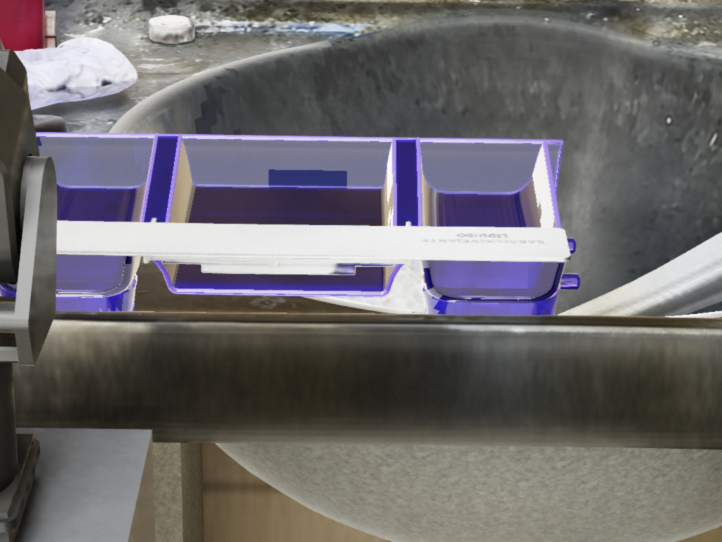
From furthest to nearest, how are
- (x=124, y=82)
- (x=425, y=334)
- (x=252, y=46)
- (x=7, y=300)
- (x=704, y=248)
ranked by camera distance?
(x=252, y=46)
(x=124, y=82)
(x=704, y=248)
(x=425, y=334)
(x=7, y=300)

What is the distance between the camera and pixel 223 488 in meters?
1.517

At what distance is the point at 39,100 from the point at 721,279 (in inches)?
15.33

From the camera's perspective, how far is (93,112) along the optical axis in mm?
1217

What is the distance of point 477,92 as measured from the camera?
53.93 inches

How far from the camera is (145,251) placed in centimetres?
92.5

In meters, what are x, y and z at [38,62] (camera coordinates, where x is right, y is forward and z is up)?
(-0.182, 1.213, 0.117)

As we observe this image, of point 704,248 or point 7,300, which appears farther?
point 704,248

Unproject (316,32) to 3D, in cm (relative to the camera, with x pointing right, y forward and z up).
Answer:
(-2.8, 135.3, 15.0)

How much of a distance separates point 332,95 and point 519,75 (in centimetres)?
12.2

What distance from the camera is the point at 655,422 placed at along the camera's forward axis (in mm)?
945

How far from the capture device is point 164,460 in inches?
52.55

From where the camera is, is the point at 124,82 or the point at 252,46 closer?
the point at 124,82

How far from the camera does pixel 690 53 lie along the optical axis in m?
1.337

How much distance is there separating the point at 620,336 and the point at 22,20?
484 millimetres

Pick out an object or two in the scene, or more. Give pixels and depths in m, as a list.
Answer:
- purple plastic container (456, 195): 1.052 m

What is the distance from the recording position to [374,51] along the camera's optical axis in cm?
135.0

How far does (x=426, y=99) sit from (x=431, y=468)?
422 mm
